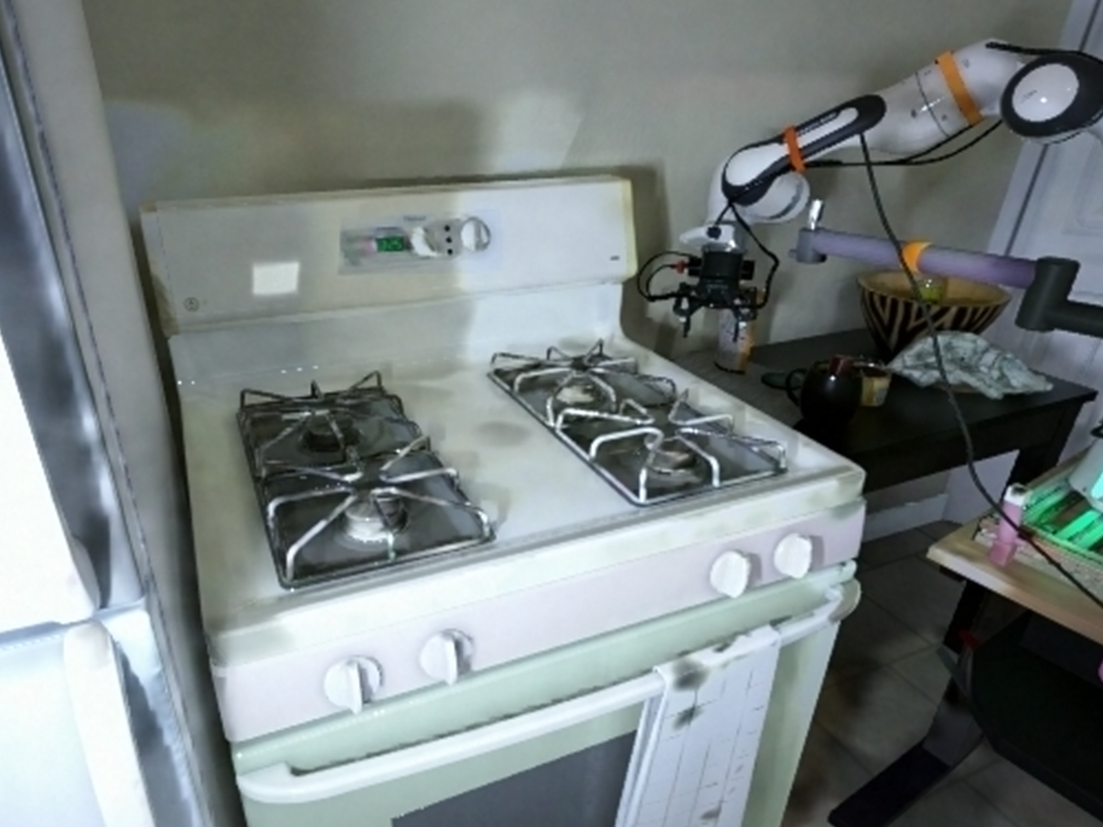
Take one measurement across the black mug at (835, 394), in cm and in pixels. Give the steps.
True size ≈ 13.7 cm
Edge pixels: (788, 394), (862, 394)
Apparent size = 862 − 788 = 74 px
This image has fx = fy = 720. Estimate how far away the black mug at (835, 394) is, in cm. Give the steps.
Depth = focal length × true size ÷ apparent size = 720 × 13.7 ÷ 74 = 133.3 cm
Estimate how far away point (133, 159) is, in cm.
111.6
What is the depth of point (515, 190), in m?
1.138
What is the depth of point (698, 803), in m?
0.896
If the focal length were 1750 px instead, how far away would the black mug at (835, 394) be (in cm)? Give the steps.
Depth = focal length × true size ÷ apparent size = 1750 × 13.7 ÷ 74 = 324.0 cm
